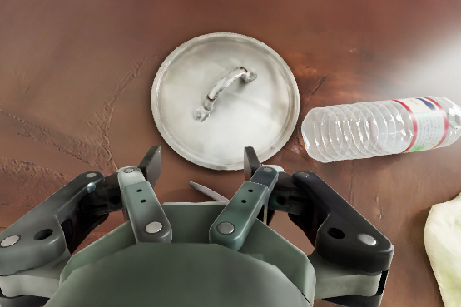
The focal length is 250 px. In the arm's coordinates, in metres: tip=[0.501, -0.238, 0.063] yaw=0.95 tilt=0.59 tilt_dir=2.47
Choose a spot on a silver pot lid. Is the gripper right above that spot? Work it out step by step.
Silver pot lid: at (192, 102)
Where the gripper would land: (204, 173)
Offset right in the image ≈ -0.016 m
Offset up in the image ≈ 0.087 m
Image right, in the arm's axes = (cos(yaw), sin(yaw)) = (cos(0.95), sin(0.95)) = (0.582, 0.813)
Image up, in the arm's axes = (-sin(yaw), cos(yaw)) = (-0.813, 0.582)
Move = offset right * image right + offset up * image up = -0.016 * (0.582, 0.813) + 0.087 * (-0.813, 0.582) = (-0.080, 0.038) m
Goal = tip + move = (0.501, -0.238) + (-0.080, 0.038) = (0.421, -0.200) m
Distance to move = sqrt((-0.080)^2 + 0.038^2) = 0.089 m
Lined up (within 0.02 m)? 0.089 >= 0.02, so no
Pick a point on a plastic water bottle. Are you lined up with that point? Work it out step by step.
Plastic water bottle: at (342, 122)
Where the gripper would land: (204, 173)
Offset right in the image ≈ 0.143 m
Offset up in the image ≈ 0.046 m
Image right, in the arm's axes = (cos(yaw), sin(yaw)) = (cos(0.95), sin(0.95)) = (0.582, 0.813)
Image up, in the arm's axes = (-sin(yaw), cos(yaw)) = (-0.813, 0.582)
Move = offset right * image right + offset up * image up = 0.143 * (0.582, 0.813) + 0.046 * (-0.813, 0.582) = (0.046, 0.143) m
Goal = tip + move = (0.501, -0.238) + (0.046, 0.143) = (0.547, -0.095) m
Distance to move = sqrt(0.046^2 + 0.143^2) = 0.150 m
Lined up (within 0.02 m)? 0.150 >= 0.02, so no
